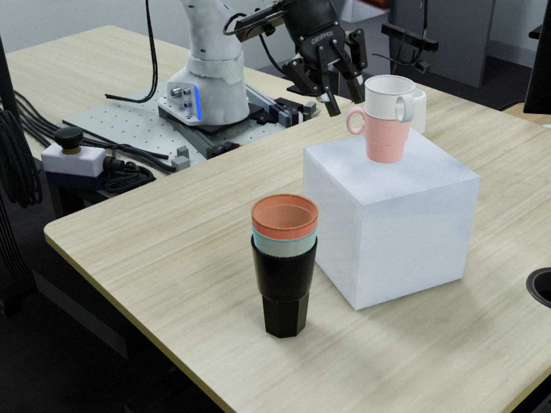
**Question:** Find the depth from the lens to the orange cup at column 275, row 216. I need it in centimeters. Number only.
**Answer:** 78.0

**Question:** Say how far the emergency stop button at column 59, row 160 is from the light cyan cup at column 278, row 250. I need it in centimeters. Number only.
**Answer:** 68.4

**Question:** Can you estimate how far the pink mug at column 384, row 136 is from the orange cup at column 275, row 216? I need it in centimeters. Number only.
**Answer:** 17.3

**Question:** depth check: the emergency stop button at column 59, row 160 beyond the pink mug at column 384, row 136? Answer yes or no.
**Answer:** Yes.

